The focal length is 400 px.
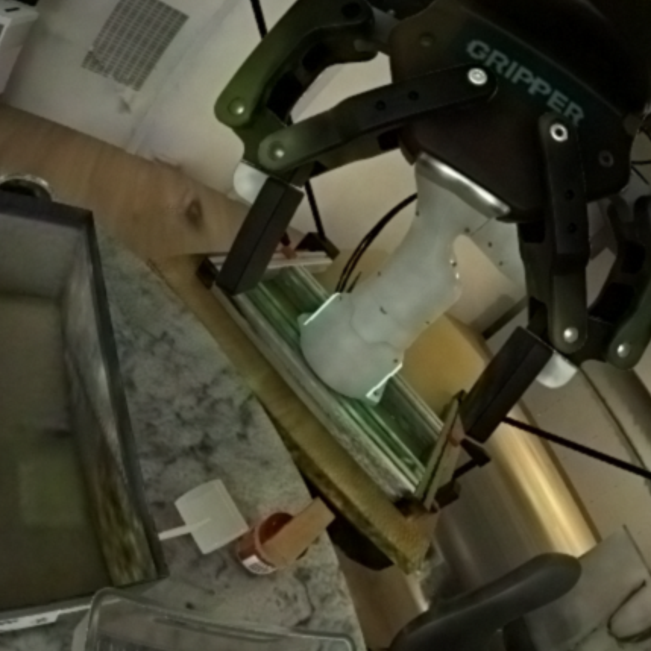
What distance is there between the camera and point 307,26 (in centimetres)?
9.4

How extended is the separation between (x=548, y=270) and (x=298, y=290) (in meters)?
0.662

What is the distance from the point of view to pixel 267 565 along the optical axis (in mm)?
288

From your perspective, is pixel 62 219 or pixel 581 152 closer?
pixel 581 152

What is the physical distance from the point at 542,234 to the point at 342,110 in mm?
75

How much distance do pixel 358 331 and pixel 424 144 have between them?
1.470 feet

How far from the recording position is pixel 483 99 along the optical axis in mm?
88

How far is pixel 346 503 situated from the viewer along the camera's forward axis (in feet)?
1.615

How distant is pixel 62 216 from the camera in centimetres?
29.9

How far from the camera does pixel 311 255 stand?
2.918ft

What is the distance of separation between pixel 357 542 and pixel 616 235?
1.727 ft

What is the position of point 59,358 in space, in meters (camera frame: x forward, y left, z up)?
(0.321, 0.252, -0.025)

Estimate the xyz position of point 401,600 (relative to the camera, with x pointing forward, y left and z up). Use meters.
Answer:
(1.256, -0.274, -1.051)

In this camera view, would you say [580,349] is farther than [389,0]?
No

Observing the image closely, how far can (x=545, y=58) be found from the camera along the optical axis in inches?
3.33

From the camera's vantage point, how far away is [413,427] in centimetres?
70.5

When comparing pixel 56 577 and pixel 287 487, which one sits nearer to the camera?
pixel 56 577
